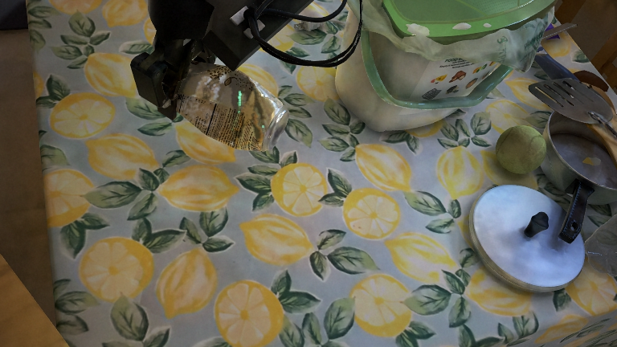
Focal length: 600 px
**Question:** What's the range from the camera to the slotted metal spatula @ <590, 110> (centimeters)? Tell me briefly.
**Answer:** Estimated at 87.5 cm.

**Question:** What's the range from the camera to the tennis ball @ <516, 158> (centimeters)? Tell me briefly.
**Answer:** Close to 81.1 cm.

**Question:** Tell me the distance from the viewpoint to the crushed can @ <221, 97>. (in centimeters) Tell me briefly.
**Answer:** That's 65.9 cm.

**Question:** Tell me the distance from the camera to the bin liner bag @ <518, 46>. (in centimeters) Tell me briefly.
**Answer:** Depth: 72.0 cm.

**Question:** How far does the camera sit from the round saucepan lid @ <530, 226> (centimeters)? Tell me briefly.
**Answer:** Roughly 74.7 cm.

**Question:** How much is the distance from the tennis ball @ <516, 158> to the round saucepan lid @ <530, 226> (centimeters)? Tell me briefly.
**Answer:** Straight line: 10.8 cm.

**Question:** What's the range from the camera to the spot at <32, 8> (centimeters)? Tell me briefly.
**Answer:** About 85.9 cm.

